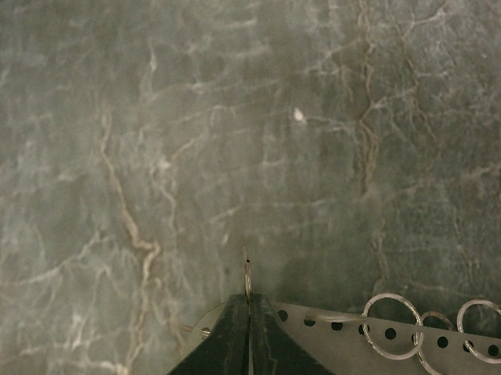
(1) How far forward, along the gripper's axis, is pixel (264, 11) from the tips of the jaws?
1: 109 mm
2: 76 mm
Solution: 1
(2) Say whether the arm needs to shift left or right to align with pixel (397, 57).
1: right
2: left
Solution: 1
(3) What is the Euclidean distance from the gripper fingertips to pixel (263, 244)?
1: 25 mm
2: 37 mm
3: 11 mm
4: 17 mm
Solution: 2
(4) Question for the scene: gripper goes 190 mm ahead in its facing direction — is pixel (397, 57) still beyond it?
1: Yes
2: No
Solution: 2
